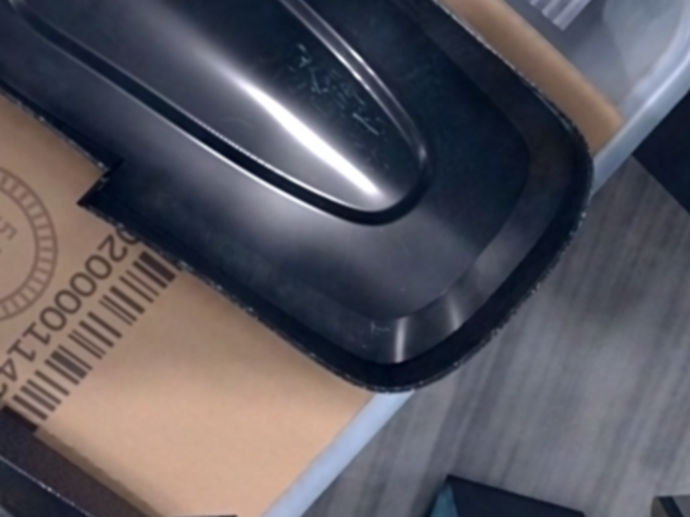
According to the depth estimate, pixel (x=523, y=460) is one hundred twenty-five centimetres from the camera.
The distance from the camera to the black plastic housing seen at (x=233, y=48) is fifty-four centimetres.
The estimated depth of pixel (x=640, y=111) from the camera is sixty-one centimetres.
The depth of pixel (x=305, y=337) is fifty-four centimetres.
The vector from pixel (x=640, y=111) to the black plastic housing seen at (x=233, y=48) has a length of nineteen centimetres.
